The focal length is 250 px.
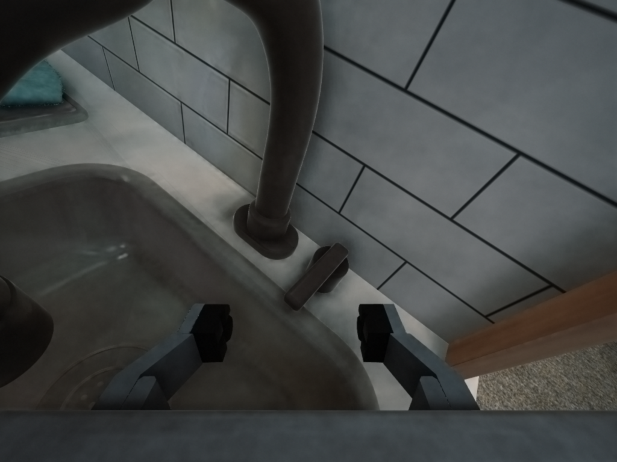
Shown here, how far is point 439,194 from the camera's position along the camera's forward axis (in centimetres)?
11.1

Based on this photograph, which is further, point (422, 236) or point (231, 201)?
point (231, 201)

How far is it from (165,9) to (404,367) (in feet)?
0.733

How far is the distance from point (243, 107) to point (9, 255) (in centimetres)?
15.9

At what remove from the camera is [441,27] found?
83 millimetres

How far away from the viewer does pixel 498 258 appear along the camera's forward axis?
4.39 inches

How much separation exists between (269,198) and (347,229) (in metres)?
0.053

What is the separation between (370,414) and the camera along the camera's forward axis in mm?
62

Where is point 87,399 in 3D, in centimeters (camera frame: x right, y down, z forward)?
(-11.8, 9.0, 13.2)

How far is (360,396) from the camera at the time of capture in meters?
0.115

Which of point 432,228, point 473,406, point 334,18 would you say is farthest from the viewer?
point 432,228

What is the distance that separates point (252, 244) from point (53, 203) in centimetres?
12.0

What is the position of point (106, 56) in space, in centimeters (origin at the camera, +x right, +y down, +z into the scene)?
(-16.9, -14.6, 20.6)

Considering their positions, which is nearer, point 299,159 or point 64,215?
point 299,159

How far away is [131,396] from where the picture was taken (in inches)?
2.82

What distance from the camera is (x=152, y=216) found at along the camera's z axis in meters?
0.158

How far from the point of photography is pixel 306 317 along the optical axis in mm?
132
